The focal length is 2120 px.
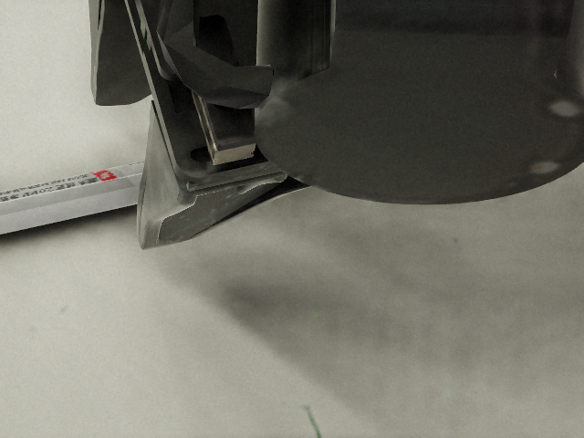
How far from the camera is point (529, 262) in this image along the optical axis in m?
0.55

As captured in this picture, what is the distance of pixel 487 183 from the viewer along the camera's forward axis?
0.37 meters

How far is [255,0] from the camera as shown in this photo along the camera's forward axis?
1.469ft

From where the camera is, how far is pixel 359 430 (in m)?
0.53

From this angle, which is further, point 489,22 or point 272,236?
point 272,236

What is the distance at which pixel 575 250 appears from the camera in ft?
1.81

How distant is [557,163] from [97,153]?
0.22 m

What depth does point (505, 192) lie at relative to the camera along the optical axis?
36.9 centimetres

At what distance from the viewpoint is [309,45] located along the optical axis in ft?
1.09

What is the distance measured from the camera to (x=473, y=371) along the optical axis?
539 millimetres

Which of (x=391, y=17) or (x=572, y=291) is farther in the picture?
(x=572, y=291)

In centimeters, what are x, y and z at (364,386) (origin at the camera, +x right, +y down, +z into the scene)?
(1.8, 4.2, 53.6)

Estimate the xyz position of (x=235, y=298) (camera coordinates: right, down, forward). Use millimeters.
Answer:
(-14, 21, 545)

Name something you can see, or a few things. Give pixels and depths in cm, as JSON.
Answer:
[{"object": "white pen", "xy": [36, 202], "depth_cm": 54.1}]

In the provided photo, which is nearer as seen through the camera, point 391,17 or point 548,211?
point 391,17

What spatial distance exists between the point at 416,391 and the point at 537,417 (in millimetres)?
31

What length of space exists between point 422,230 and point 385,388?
1.76 inches

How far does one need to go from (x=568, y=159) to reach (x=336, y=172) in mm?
39
